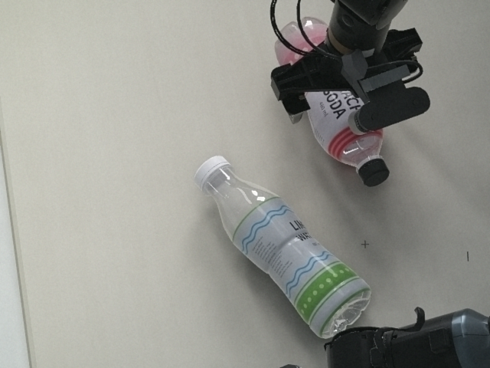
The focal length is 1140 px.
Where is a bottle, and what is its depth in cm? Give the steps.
Pixel: (307, 263)
Edge pixels: (209, 177), (354, 321)
Size in pixels = √((354 − 209)² + (321 − 177)²) = 204 px
Actual size ≈ 21.4 cm
Depth = focal length × actual size / size in pixels = 1140 × 21.4 / 204 = 119.6 cm
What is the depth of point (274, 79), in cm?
116.1
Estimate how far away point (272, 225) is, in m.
1.15
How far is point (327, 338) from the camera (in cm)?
114.6
